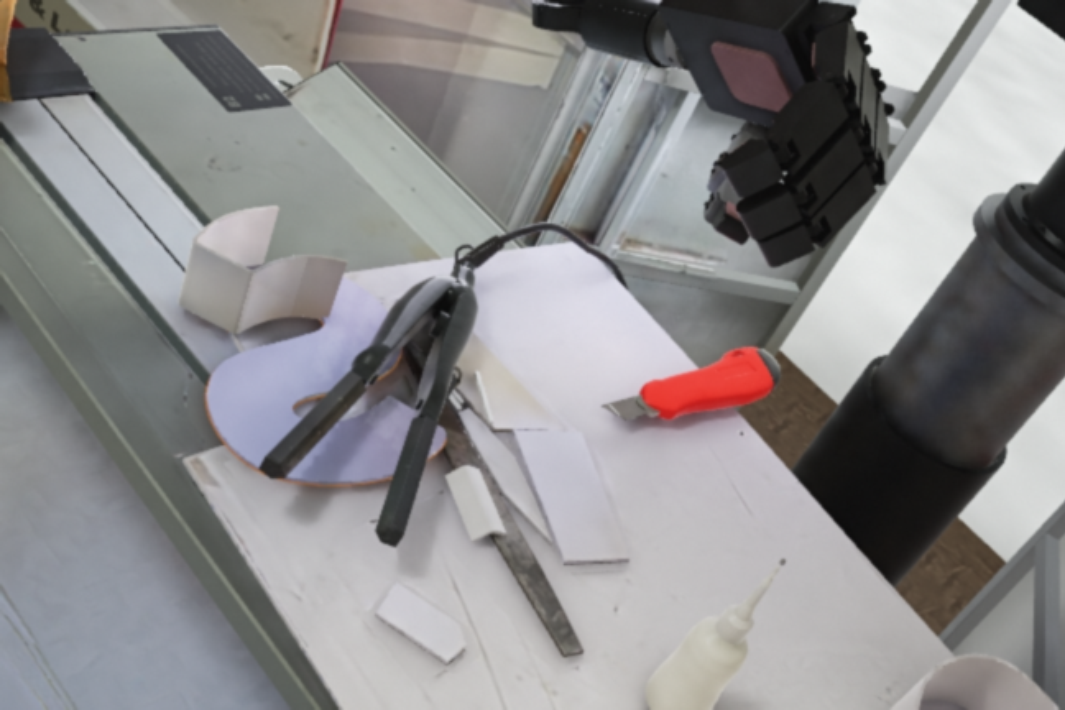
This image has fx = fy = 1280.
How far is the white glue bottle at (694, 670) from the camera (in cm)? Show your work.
Actual size ~ 3.5 cm
Edges: (672, 652), (721, 692)
Size in the image = sqrt((721 - 672)**2 + (692 - 652)**2) = 63 px
Depth = focal length * actual size / size in the image = 1280 * 3.5 / 63 = 71.1 cm
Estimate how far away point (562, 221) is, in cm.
198.6
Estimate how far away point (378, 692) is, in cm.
66.9
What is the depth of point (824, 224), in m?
0.856
